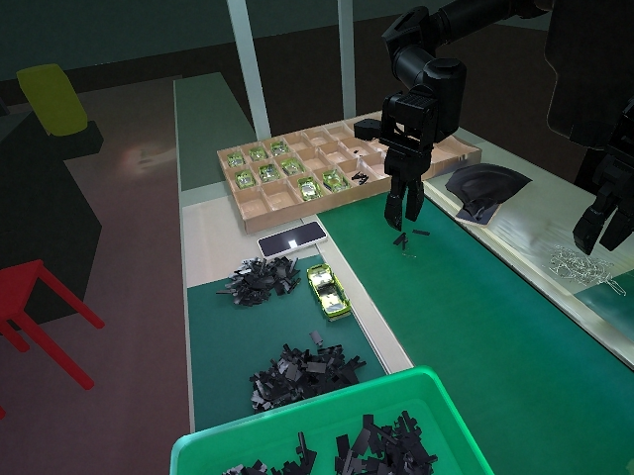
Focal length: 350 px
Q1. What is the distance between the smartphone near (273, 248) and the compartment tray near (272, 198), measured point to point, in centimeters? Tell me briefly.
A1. My estimate is 23.5 centimetres.

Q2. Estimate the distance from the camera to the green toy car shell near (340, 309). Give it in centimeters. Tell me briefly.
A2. About 66.7 centimetres from the camera.

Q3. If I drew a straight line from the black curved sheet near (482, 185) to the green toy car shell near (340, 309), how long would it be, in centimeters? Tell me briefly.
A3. ~49.2 centimetres

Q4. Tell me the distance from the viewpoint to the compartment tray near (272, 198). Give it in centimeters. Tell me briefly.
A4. Depth: 101.5 centimetres.

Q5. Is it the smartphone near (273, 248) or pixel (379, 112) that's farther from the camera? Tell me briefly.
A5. Pixel (379, 112) is deeper.

